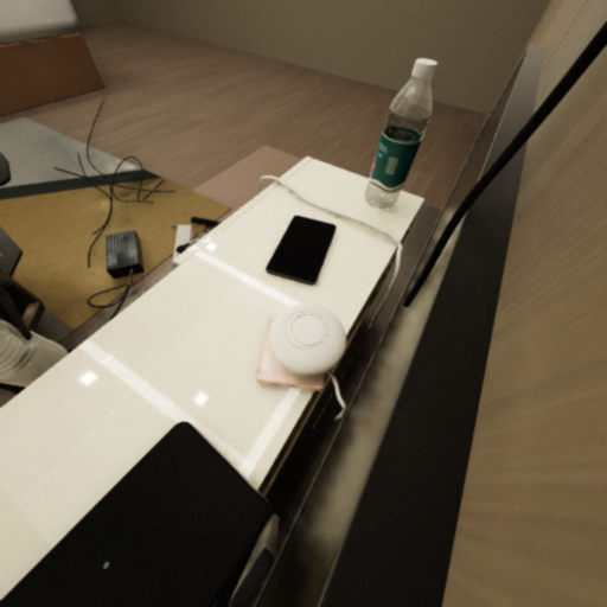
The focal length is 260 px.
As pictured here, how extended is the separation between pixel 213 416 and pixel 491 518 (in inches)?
10.93

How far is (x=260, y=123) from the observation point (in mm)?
1755

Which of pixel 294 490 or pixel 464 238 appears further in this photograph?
pixel 294 490

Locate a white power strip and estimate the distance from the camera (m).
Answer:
(183, 240), 1.018 m

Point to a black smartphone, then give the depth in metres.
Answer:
[294, 249], 0.447 metres

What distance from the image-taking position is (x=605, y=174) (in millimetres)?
108

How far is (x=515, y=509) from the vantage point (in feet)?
0.23

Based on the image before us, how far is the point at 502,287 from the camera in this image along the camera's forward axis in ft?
0.49

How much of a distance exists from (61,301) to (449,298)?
3.738ft

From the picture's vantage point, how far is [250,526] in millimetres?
220

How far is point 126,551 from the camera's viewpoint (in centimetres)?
20.6

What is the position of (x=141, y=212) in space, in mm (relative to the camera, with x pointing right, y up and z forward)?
(-715, 400, 1142)

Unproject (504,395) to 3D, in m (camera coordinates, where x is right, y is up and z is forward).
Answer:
(0.076, -0.035, 0.098)

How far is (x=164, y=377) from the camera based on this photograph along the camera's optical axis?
1.038ft

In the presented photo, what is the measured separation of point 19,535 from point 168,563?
148 mm

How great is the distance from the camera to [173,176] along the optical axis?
1334 millimetres

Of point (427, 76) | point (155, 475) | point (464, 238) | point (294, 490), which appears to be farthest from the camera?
point (294, 490)

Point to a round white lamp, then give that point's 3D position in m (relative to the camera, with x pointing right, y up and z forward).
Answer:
[312,343], at (0.010, -0.043, 0.281)

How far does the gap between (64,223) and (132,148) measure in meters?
0.67

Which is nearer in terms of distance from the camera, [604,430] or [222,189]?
[604,430]

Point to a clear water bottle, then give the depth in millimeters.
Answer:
(388, 174), 474 millimeters
